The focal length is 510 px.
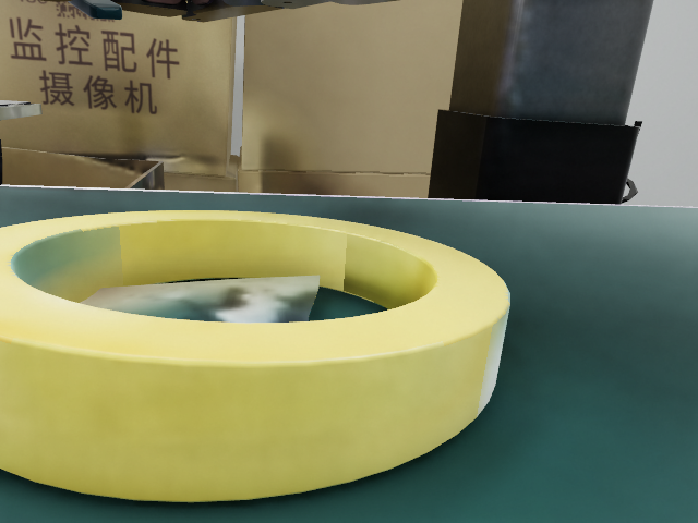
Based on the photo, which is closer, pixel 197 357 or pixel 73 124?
pixel 197 357

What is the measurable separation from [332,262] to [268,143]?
1129 millimetres

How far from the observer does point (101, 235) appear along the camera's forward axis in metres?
0.129

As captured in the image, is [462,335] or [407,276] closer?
[462,335]

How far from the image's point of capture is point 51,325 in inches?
2.75

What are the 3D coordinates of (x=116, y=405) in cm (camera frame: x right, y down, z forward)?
(-3.0, 1.8, 6.6)

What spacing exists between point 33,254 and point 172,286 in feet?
0.113

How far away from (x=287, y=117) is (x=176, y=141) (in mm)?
284

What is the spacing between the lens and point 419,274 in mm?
124

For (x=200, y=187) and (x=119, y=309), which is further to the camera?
(x=200, y=187)

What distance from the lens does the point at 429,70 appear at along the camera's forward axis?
123.8 centimetres

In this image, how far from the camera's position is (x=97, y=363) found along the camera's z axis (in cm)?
6.4

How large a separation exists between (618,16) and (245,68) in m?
0.908

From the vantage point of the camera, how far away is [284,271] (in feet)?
0.501

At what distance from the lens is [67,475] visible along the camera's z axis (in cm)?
7.0

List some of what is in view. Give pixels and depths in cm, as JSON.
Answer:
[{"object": "yellow tape roll", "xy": [163, 379], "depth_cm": 6.4}]

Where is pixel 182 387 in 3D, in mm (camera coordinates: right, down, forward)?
(-21, 16, 65)

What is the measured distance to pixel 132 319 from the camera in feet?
0.244
